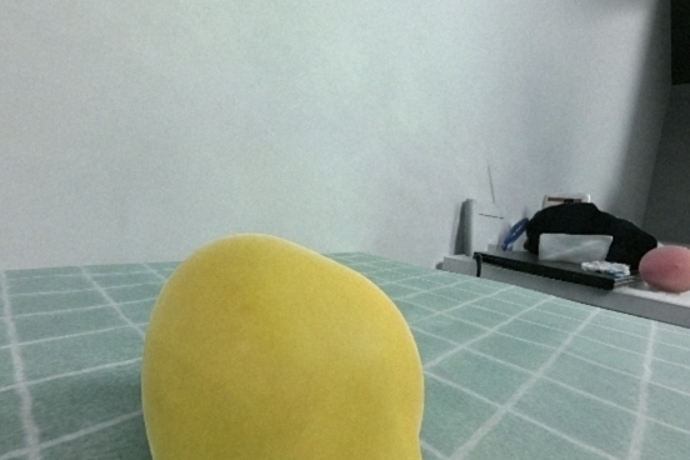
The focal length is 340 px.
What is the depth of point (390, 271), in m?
0.403
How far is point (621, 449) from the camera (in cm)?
12.2
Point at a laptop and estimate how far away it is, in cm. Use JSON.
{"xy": [555, 269], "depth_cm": 58.8}
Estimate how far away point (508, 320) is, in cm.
26.2
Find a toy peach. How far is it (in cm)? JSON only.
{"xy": [683, 276], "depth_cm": 53.8}
